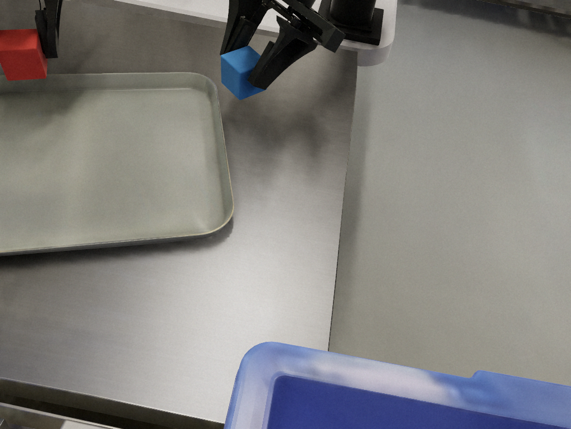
1. Does the spot at pixel (398, 56) appear deeper in the image than the blue block seen at (231, 66)?
Yes
2. What's the distance from my viewpoint to the red block seen at (19, 50), in inches?
Its depth is about 18.1 inches.
3. From where this photo was taken, how far away is the spot at pixel (72, 261), in inches?
Roughly 16.2 inches from the viewpoint.
4. how far apart the red block seen at (19, 50) and the blue block seen at (231, 66)
In inches, please.
Estimated: 8.1 inches.
5. Depth-wise, which is further back, the spot at pixel (490, 365) or the spot at pixel (184, 186)?
The spot at pixel (490, 365), I'd say.
6. How much distance separates the camera from the spot at pixel (298, 318), in inches?
The depth is 15.7 inches.
7. What's the z-distance of the spot at pixel (126, 71) from the camera, in inches?
I'd estimate 23.6 inches.
8. If I'm looking through this camera, how far away is the spot at pixel (268, 14), in inches?
31.6 inches.
